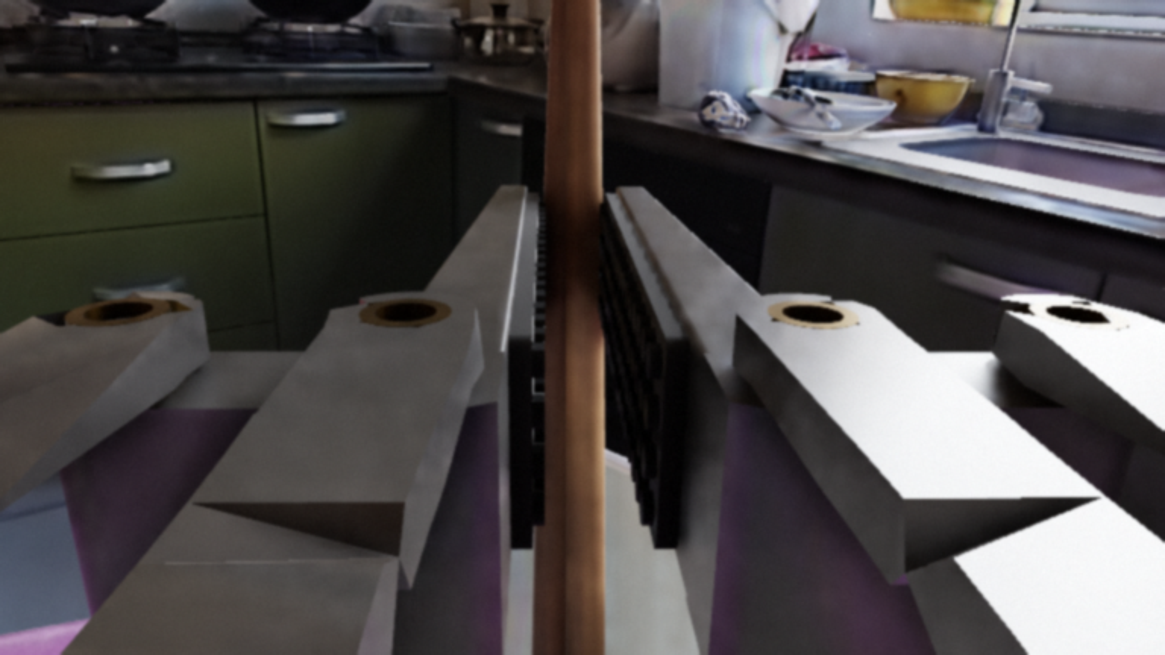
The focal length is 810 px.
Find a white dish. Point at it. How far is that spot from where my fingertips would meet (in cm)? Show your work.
Where the fingertips would meet: at (571, 254), depth ≈ 13.5 cm
White dish: at (841, 112), depth ≈ 109.5 cm
Ahead = object depth − fingertip depth = 109.5 − 13.5 = 96.0 cm
Right of the fingertips ≈ 35.4 cm
Down from the fingertips ≈ -28.0 cm
Distance = √(ahead² + right² + down²) = √(96.0² + 35.4² + (-28.0)²) = 106.1 cm
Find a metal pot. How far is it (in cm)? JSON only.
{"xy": [513, 44], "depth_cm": 194.0}
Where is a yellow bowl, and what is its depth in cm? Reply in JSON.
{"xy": [932, 97], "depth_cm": 127.4}
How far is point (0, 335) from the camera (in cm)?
4.7
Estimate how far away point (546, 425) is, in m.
0.139
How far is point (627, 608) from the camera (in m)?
0.175
